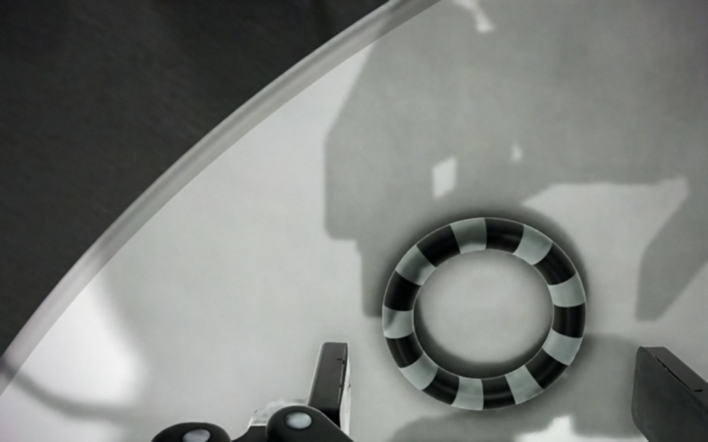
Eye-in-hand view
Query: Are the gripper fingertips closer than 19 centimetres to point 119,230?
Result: Yes.
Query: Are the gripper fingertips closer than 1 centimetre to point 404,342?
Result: No.
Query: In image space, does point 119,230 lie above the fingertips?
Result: Yes.
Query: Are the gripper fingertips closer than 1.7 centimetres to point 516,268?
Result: No.
